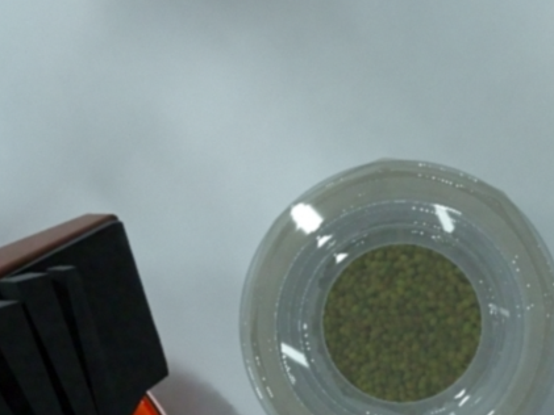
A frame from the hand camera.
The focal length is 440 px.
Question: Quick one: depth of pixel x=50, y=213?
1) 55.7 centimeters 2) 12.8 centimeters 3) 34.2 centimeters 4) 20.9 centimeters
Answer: 3

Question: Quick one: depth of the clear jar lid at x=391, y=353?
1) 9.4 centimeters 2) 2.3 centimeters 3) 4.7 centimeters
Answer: 1

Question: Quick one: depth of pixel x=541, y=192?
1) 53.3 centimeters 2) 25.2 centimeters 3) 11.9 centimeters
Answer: 2

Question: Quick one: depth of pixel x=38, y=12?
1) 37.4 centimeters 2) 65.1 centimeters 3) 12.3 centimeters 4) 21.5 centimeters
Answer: 1

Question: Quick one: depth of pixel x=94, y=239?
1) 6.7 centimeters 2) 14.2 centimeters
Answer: 1

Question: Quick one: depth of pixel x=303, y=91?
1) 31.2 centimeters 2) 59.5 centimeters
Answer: 1

